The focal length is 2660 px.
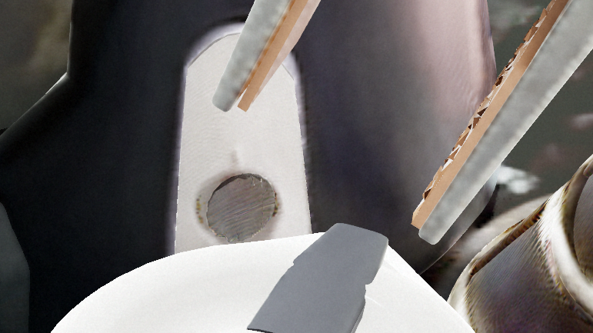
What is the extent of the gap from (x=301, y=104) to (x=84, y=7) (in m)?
0.06

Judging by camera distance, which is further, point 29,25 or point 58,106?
point 29,25

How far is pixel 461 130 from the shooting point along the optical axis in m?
0.71

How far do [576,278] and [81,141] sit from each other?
4.98 inches

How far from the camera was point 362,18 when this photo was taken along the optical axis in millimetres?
659

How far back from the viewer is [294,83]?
0.66 meters

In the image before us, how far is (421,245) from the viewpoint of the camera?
0.71m

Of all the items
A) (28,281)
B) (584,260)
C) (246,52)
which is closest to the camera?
(246,52)

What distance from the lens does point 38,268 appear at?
2.235 feet

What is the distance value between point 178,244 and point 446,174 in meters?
0.20

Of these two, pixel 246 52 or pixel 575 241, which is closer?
pixel 246 52

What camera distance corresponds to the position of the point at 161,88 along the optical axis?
2.122 ft

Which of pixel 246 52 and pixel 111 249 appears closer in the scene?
pixel 246 52

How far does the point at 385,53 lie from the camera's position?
672 mm

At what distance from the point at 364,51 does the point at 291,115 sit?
25 millimetres

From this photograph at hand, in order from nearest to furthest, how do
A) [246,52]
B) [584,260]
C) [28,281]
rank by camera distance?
1. [246,52]
2. [584,260]
3. [28,281]

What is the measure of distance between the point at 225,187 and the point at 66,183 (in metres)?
0.04

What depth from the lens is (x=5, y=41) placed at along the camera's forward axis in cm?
72.0

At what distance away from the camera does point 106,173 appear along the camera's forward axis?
66.1 cm

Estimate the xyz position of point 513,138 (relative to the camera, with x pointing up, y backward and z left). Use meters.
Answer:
(0.005, -0.472, -0.038)

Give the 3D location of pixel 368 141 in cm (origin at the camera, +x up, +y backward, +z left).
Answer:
(0.6, -68.1, -1.8)

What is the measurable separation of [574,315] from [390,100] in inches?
3.07

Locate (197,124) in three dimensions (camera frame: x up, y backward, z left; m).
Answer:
(0.010, -0.650, 0.024)
